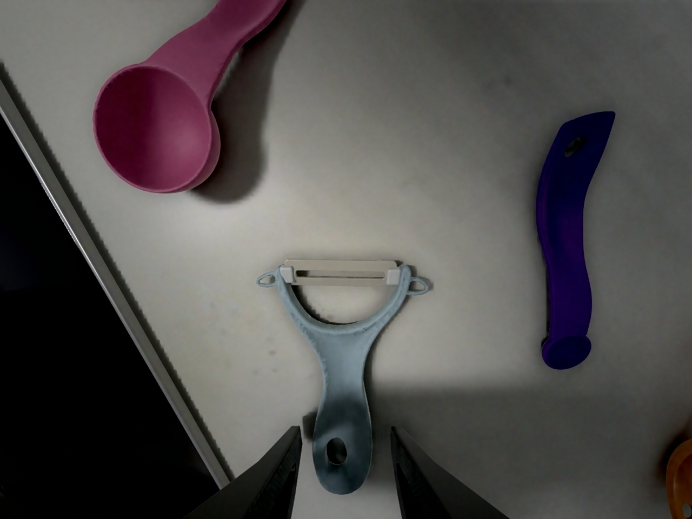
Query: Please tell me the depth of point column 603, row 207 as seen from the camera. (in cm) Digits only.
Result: 9.2
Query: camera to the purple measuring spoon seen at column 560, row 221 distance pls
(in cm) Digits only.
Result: 9.1
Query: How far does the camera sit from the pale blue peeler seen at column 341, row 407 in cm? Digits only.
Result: 10.6
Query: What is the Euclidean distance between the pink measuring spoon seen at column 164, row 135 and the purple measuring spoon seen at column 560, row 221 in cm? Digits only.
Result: 17.1
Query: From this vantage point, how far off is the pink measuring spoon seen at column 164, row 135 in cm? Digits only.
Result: 8.8
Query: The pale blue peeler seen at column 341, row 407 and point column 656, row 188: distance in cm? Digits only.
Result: 17.0
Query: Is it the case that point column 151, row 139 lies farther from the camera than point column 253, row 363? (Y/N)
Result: N
